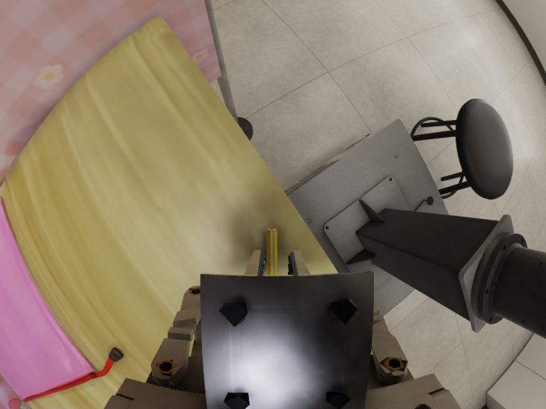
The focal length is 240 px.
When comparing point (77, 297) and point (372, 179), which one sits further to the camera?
point (372, 179)

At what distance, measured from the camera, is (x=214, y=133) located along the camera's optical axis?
168 mm

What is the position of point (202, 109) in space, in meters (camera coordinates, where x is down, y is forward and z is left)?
(-0.072, 0.165, 0.053)

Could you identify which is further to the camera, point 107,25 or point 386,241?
point 386,241

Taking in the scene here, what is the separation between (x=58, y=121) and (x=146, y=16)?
12.9cm

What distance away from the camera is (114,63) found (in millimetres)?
153

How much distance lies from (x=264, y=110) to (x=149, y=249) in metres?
0.841

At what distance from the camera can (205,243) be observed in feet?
0.565

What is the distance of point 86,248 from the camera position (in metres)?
0.164

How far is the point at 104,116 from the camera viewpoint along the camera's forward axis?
0.517 feet

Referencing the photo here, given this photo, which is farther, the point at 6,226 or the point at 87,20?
the point at 6,226

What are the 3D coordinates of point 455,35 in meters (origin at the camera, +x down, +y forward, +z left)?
(-1.118, 0.957, -1.203)

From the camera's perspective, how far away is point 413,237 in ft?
1.305

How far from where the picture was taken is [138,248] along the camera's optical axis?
16.8 centimetres

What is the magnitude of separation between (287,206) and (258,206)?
0.070 ft

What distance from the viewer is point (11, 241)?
151mm

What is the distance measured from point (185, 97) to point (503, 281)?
0.395m
